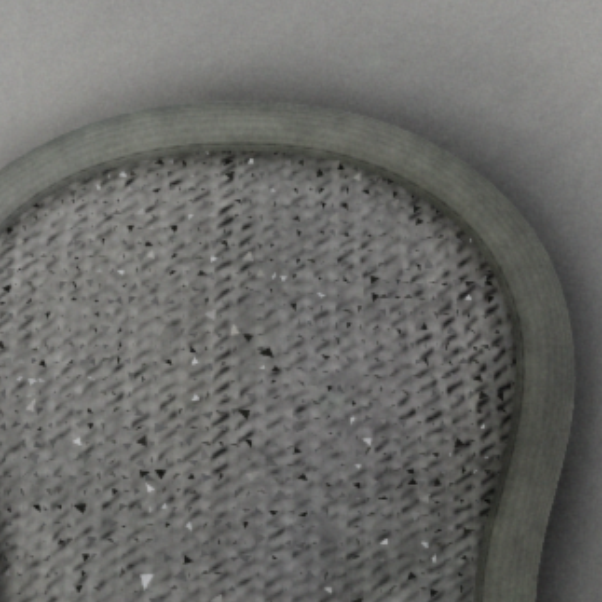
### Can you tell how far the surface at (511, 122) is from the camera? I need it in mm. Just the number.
229

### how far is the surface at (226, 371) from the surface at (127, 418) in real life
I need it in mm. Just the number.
15

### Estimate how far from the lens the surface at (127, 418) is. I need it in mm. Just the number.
193

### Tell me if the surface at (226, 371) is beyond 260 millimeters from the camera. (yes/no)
no

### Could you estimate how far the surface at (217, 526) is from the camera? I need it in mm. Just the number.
190

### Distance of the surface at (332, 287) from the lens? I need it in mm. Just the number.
201

